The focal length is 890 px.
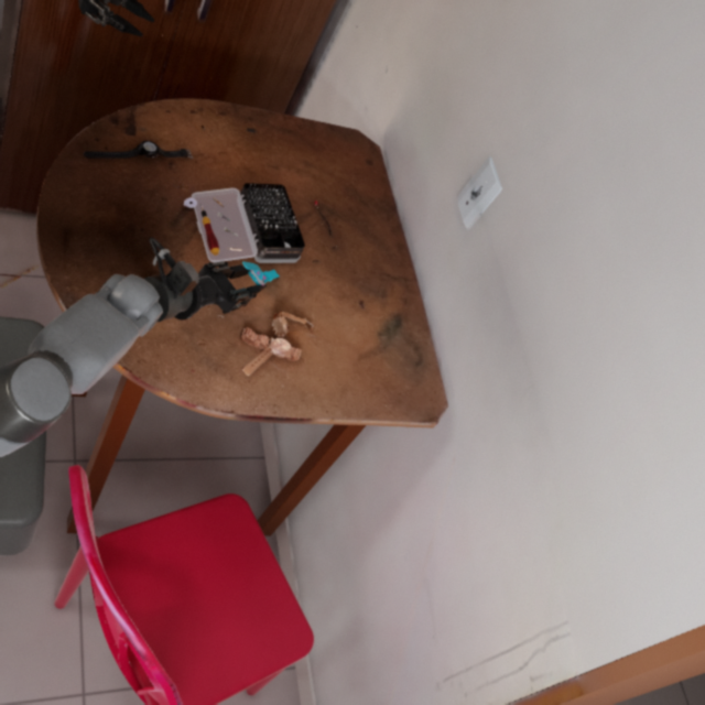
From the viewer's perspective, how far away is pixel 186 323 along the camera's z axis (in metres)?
1.591

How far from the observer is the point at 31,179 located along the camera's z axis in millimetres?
2652

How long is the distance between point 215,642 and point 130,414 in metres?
0.505

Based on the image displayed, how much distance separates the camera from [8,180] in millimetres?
2641

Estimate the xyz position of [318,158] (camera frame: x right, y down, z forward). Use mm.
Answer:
(-74, -428, 1963)

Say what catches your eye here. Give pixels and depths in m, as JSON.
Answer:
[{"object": "black bit case", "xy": [251, 212], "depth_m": 1.733}, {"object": "red chair", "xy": [198, 615], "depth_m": 1.867}, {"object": "rose gold link watch", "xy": [279, 346], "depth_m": 1.615}, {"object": "black watch", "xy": [144, 147], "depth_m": 1.748}]

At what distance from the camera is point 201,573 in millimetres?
1917

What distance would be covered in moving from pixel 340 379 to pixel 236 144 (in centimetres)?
58.1

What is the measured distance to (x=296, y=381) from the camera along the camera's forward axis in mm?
1618

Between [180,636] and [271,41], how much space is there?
150.5 centimetres

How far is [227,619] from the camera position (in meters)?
1.886

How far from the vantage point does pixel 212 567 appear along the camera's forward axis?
1933 mm

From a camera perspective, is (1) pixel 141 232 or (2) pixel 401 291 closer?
(1) pixel 141 232

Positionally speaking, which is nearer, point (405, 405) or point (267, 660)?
point (405, 405)

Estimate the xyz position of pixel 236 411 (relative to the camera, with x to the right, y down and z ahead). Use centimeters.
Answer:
(-20.0, 10.1, 153.4)

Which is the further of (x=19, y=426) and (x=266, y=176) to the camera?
(x=266, y=176)

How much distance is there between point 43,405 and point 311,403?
61.6 cm

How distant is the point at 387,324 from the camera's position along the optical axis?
178.0cm
